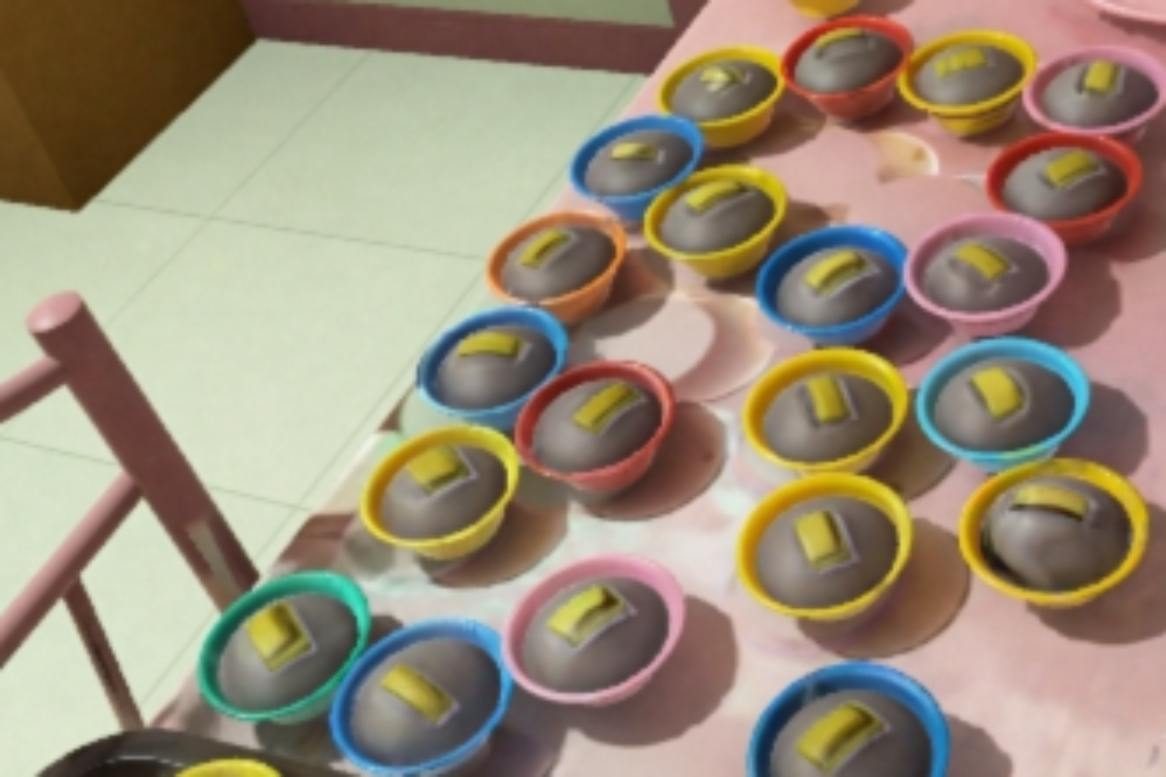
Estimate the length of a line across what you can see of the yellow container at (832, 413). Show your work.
Real size ≈ 7.6 cm
Edges: (742, 413), (906, 413)
Size in the image = 906 - 742 = 164 px
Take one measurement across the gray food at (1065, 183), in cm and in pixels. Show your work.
Real size ≈ 6.0 cm
Edges: (1005, 183), (1126, 183)
Size in the image = 1126 - 1005 = 121 px
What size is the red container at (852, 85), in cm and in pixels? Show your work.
Real size ≈ 7.0 cm
Edges: (781, 68), (902, 68)
Size in the image = 902 - 781 = 121 px
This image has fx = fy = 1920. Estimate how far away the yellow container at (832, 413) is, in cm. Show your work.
Depth = focal length · real size / size in the image = 1920 · 7.6 / 164 = 89.0 cm
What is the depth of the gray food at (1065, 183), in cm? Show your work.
Depth = focal length · real size / size in the image = 1920 · 6.0 / 121 = 95.2 cm
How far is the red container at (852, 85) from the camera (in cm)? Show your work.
Depth = focal length · real size / size in the image = 1920 · 7.0 / 121 = 111.1 cm
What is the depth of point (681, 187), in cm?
102.7
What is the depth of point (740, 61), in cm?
110.3
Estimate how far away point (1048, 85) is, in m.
1.029
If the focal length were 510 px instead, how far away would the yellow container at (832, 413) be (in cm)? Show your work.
Depth = focal length · real size / size in the image = 510 · 7.6 / 164 = 23.6 cm
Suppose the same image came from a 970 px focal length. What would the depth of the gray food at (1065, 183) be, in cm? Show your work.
Depth = focal length · real size / size in the image = 970 · 6.0 / 121 = 48.1 cm
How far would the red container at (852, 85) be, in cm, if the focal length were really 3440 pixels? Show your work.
Depth = focal length · real size / size in the image = 3440 · 7.0 / 121 = 199.0 cm
